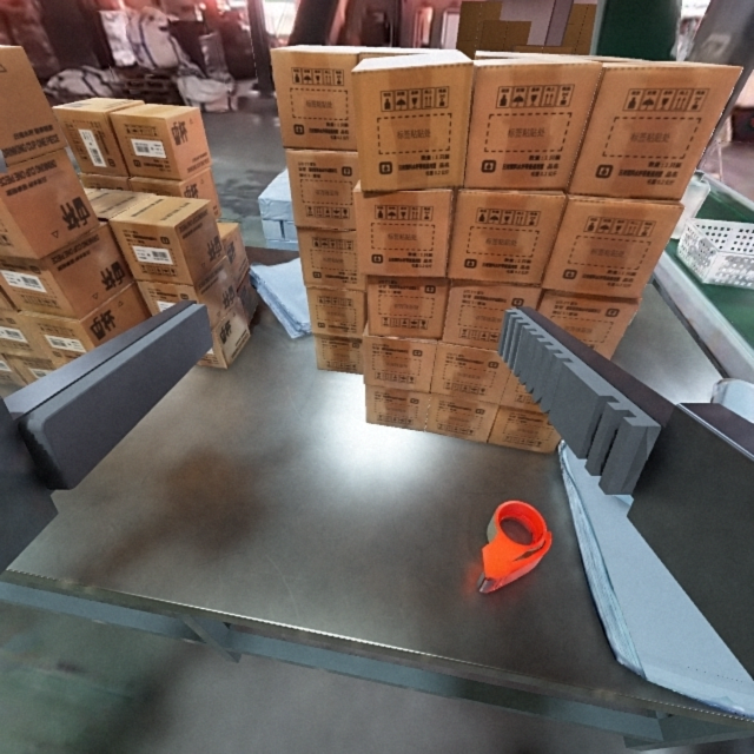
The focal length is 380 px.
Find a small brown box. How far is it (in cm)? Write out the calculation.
Pixel: (423, 88)
Endpoints: (356, 127), (468, 118)
Span in the image = sqrt((468 - 356)^2 + (127 - 118)^2) = 112 px
True span: about 12.7 cm
Depth = focal length * true span / span in the image = 380 * 12.7 / 112 = 43.1 cm
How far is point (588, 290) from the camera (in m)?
0.52
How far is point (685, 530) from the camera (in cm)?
4.6
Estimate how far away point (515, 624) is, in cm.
54.8
